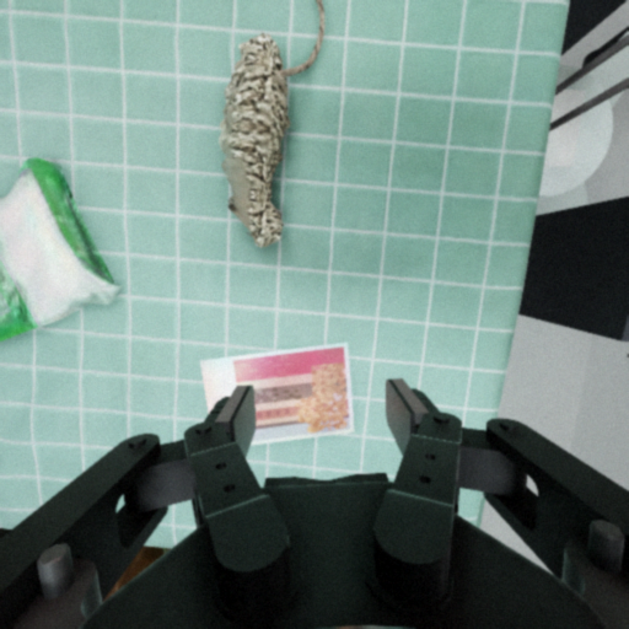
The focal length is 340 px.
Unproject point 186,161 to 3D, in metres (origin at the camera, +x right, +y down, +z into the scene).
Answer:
(-0.114, -0.135, 0.297)

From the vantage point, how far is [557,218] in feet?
1.404

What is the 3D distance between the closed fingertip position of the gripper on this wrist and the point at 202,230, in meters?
0.219

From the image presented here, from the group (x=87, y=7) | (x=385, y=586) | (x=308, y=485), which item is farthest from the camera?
(x=87, y=7)

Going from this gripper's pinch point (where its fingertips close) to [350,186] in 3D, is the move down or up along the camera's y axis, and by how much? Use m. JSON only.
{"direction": "up", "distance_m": 0.155}

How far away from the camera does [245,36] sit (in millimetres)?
281

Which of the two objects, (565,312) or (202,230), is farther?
(565,312)

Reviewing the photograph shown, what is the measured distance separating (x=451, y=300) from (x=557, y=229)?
0.233 m

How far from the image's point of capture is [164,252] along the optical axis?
1.013 ft

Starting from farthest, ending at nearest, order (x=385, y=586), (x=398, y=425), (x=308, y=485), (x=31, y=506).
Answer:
(x=31, y=506) > (x=398, y=425) > (x=308, y=485) > (x=385, y=586)

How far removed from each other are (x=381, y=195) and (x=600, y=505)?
27.2cm

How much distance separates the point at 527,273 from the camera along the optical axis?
1.557 feet

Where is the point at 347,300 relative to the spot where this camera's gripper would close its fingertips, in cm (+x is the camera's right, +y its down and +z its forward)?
(2.8, -5.4, 16.1)

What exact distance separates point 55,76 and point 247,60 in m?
0.179

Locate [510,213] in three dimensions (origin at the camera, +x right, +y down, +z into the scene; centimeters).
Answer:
(17.5, -9.0, 29.9)

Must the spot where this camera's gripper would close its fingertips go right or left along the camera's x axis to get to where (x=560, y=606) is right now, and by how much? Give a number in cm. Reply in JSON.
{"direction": "right", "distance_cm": 3.5}

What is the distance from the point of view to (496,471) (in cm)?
10.0

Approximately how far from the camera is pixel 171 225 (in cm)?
30.5

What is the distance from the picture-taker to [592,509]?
0.069 metres

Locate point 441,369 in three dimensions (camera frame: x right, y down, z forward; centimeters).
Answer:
(12.3, 5.3, 32.4)

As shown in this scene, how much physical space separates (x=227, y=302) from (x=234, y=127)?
14.5cm

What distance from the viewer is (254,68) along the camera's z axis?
0.787ft

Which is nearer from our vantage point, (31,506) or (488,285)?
(488,285)

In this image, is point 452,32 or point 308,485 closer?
point 308,485

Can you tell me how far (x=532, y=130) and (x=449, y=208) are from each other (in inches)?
3.67

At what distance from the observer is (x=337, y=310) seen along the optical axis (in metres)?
0.315
